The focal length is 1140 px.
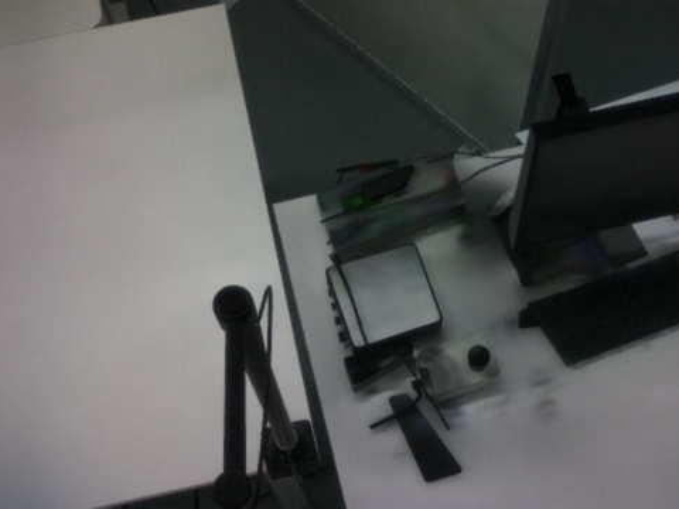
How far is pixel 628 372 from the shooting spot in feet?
5.762

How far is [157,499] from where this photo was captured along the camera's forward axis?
243.5 centimetres

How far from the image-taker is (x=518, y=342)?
177.9cm

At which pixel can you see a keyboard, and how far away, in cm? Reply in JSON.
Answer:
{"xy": [621, 320], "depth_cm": 176.9}

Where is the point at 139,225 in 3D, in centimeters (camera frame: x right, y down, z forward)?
(-31.8, -4.6, 183.2)

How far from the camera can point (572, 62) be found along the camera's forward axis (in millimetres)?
2769

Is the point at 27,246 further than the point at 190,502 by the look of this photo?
No

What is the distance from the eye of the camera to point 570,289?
1790mm

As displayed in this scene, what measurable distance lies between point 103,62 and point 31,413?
1.971ft

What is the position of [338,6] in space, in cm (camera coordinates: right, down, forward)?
(-0.2, -56.4, 260.3)

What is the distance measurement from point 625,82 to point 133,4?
1227mm

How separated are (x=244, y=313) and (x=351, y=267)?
0.739m

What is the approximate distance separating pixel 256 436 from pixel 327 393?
0.131 metres

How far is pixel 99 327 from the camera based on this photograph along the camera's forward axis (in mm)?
1775

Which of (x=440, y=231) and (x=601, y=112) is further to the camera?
(x=440, y=231)

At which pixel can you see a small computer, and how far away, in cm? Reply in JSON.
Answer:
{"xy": [391, 286], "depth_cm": 176.5}

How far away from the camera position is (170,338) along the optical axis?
1.764m

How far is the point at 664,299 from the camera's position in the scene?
177.7cm

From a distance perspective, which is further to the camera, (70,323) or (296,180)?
(296,180)
